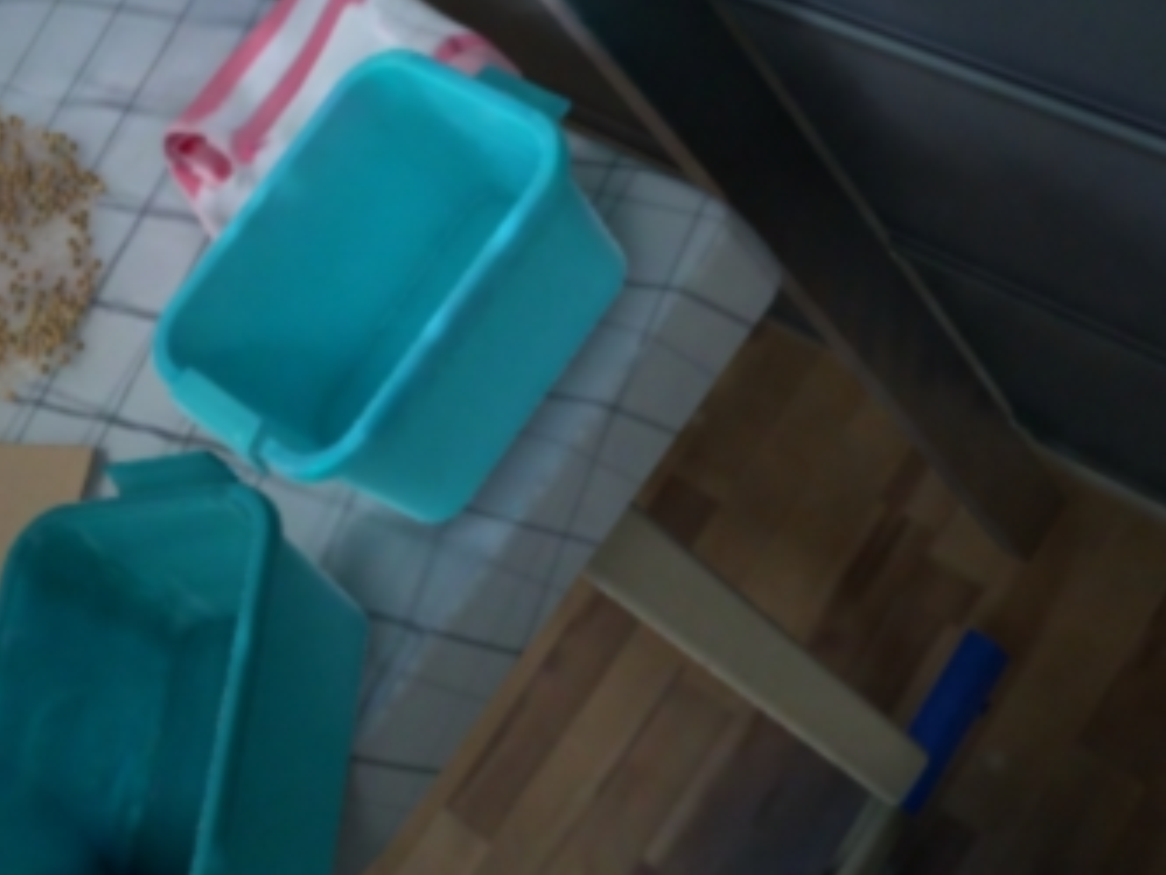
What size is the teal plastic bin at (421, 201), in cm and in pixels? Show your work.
Physical size ≈ 21.4 cm
Edge pixels: (266, 475), (542, 88)
Apparent size = √((542 - 266)² + (475 - 88)²) = 475 px
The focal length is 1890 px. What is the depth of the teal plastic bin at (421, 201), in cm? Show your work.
Distance from the camera = focal length × physical size / apparent size = 1890 × 21.4 / 475 = 85.1 cm
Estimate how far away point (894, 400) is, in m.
1.302
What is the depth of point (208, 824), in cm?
71.1
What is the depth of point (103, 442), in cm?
98.8
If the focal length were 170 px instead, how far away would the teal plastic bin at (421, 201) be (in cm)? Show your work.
Distance from the camera = focal length × physical size / apparent size = 170 × 21.4 / 475 = 7.7 cm
